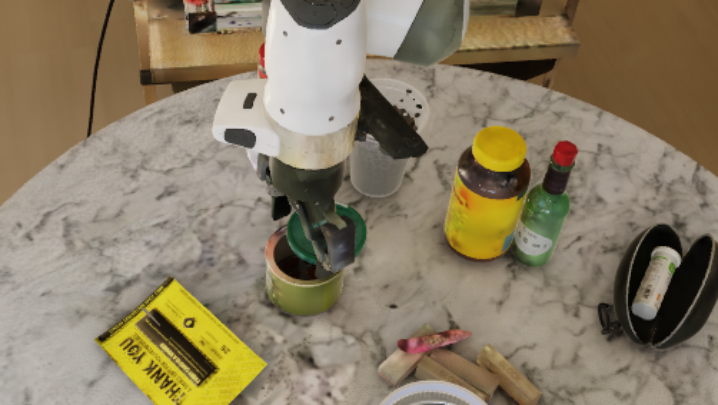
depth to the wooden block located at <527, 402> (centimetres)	104.8
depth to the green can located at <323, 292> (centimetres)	108.4
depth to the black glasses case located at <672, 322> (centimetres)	113.1
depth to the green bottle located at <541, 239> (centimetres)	113.5
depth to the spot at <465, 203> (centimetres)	111.2
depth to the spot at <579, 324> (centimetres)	113.3
